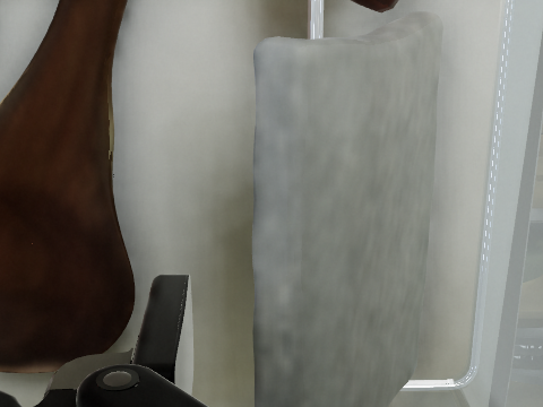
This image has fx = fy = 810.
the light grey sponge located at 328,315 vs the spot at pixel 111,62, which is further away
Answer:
the spot at pixel 111,62
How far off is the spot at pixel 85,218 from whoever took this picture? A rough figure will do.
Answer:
8 in
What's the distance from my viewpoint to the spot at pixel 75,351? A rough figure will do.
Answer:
9 in
